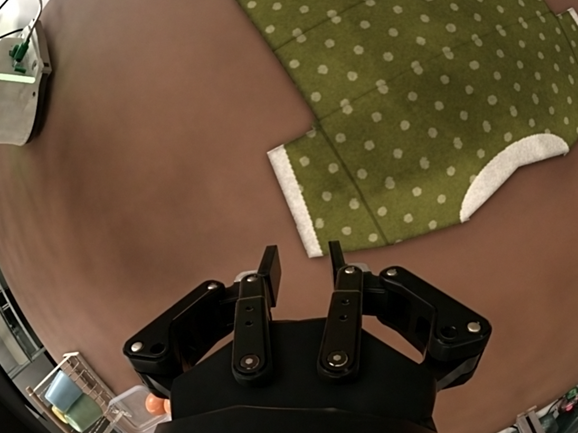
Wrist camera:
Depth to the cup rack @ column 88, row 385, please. Somewhere near 0.508 m.
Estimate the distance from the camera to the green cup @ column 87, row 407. Around 0.374 m.
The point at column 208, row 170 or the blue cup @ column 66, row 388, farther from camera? the blue cup @ column 66, row 388
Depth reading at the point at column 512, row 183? Estimated at 0.193 m.
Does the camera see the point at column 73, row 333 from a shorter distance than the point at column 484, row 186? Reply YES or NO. NO
